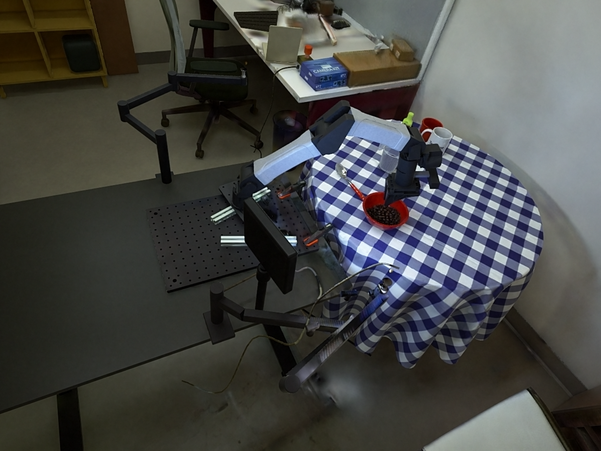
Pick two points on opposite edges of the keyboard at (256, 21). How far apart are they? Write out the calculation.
Actual size ≈ 24.4 cm
Edge pixels: (237, 21), (277, 21)
Size in pixels = 277 - 237 = 40 px
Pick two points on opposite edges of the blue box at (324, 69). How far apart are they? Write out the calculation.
Actual size ≈ 20.2 cm
Edge pixels: (305, 73), (343, 67)
Size in pixels = √((343 - 305)² + (73 - 67)²) = 38 px
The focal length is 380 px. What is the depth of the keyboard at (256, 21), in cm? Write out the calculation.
Distance = focal length × actual size / size in pixels = 380 × 24.4 / 40 = 231.8 cm
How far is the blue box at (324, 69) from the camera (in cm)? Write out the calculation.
Distance = focal length × actual size / size in pixels = 380 × 20.2 / 38 = 202.0 cm
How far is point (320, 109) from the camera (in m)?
1.91
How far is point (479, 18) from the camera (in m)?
1.73
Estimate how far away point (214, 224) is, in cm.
117.2
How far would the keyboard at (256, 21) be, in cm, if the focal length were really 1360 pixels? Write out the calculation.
Distance = focal length × actual size / size in pixels = 1360 × 24.4 / 40 = 829.6 cm
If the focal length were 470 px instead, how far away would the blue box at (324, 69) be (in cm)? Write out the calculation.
Distance = focal length × actual size / size in pixels = 470 × 20.2 / 38 = 249.8 cm
